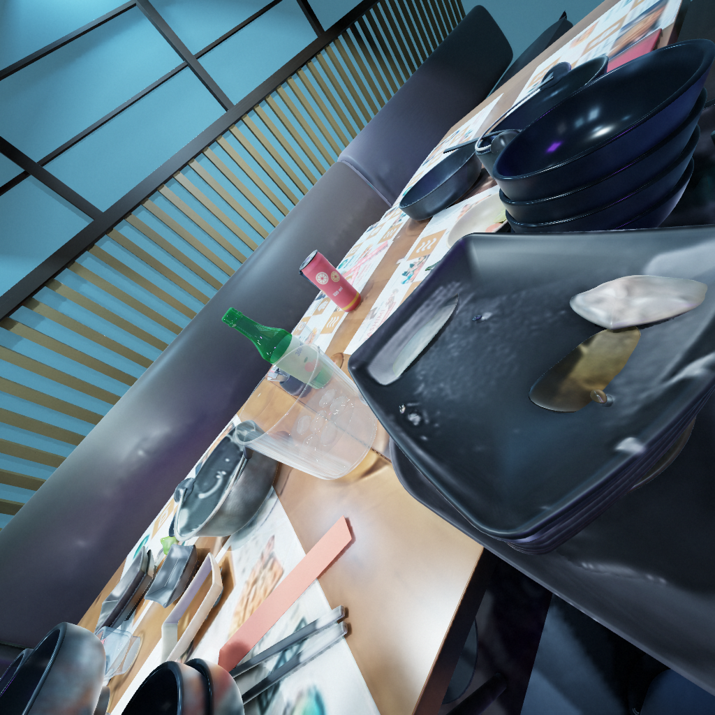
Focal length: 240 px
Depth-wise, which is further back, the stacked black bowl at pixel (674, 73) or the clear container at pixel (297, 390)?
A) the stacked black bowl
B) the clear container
B
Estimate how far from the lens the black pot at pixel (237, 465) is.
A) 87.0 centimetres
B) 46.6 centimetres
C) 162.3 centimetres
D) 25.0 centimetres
B
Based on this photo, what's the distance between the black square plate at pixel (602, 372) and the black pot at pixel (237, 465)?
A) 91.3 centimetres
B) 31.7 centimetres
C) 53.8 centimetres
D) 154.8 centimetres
C
